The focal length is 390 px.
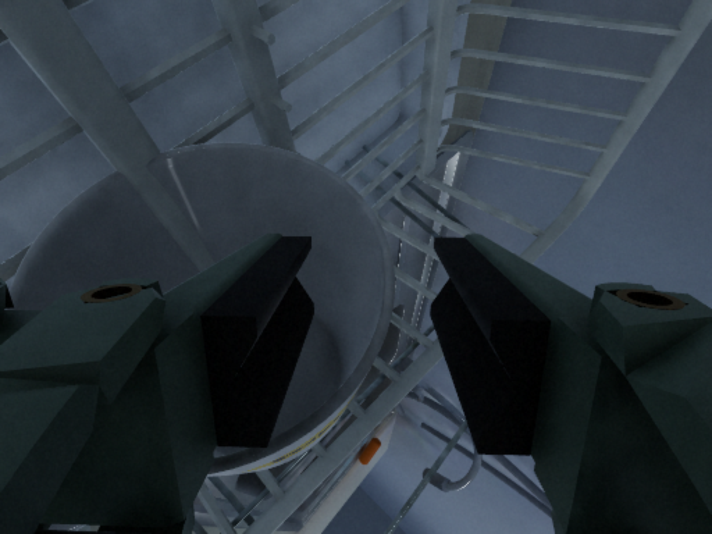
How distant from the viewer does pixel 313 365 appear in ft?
0.53

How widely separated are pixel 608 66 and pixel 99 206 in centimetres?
38.4

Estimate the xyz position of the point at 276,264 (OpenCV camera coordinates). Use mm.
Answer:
(-15, 0, 75)

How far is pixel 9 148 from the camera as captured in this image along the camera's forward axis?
0.13m

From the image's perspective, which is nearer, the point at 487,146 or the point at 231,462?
the point at 231,462

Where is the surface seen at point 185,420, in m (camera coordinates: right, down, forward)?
(-0.021, 0.019, 0.048)

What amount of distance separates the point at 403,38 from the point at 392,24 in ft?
0.05

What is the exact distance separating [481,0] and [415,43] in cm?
18.4

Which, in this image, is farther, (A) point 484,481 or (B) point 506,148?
(A) point 484,481

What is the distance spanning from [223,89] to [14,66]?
0.240ft

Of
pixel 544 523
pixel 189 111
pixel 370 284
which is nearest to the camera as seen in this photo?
pixel 370 284

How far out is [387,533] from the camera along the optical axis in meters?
0.18

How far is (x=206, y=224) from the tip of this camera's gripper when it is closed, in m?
0.06

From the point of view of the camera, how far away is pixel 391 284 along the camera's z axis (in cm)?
9.0

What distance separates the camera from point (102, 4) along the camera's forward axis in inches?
4.88

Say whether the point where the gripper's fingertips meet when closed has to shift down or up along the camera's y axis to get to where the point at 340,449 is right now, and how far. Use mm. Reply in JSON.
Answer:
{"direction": "down", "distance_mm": 89}

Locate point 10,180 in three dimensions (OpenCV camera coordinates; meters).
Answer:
(-0.116, -0.029, 0.131)

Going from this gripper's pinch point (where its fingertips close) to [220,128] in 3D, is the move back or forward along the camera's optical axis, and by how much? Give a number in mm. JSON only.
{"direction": "forward", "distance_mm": 18}

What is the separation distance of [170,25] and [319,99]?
0.302 feet

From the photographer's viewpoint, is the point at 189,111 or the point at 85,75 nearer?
the point at 85,75

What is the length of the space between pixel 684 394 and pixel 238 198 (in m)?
0.12

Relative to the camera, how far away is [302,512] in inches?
44.31

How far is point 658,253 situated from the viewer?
394 millimetres

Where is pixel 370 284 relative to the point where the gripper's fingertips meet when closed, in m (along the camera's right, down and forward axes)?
(0.000, 0.002, 0.008)

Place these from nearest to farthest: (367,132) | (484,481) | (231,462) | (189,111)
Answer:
(231,462), (189,111), (367,132), (484,481)

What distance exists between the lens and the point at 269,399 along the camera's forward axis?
6.2cm

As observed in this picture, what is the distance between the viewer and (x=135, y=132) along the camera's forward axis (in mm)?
98
